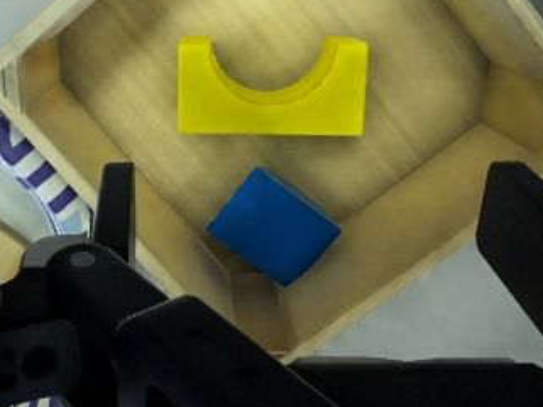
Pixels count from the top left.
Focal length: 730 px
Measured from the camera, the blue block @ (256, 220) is 26.5 cm away.
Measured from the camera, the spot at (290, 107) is 23.8 cm away.
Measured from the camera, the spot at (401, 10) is 26.3 cm away.
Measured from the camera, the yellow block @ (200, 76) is 23.3 cm away.
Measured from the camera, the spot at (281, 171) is 27.8 cm away.
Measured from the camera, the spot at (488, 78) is 27.3 cm away.
